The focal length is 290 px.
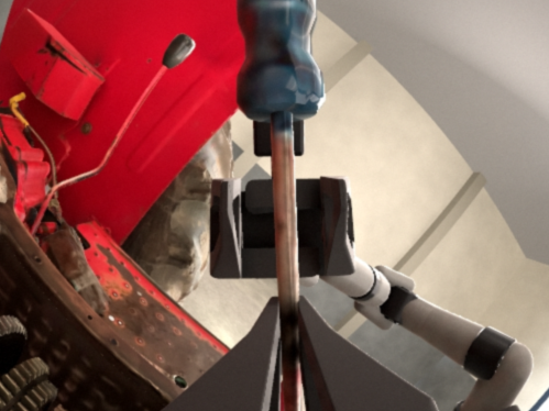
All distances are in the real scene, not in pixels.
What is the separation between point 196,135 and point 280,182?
0.505 meters

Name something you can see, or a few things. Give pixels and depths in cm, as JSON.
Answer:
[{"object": "long red lever", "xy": [178, 43], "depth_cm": 40.6}, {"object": "blue handled screwdriver", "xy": [276, 43], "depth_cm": 9.1}]

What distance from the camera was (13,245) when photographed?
0.824ft

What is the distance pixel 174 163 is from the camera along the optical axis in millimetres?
564

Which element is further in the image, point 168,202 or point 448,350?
point 168,202

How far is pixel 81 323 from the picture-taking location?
258mm

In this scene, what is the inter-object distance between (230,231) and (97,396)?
346mm

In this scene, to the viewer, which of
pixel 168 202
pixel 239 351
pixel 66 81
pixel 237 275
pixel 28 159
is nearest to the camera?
pixel 239 351

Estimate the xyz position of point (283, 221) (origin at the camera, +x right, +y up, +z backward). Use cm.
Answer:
(0.3, -0.6, -10.2)

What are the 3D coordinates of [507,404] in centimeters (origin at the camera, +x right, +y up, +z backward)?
(36.2, -30.3, -27.5)

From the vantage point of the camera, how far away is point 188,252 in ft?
2.332

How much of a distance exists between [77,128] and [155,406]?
23.08 inches

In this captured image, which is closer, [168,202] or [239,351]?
[239,351]

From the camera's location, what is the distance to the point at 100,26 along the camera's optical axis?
542 mm

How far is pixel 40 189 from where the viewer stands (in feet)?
1.363

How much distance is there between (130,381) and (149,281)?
282mm

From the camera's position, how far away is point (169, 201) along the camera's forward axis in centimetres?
67.9

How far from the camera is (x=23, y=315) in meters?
0.269
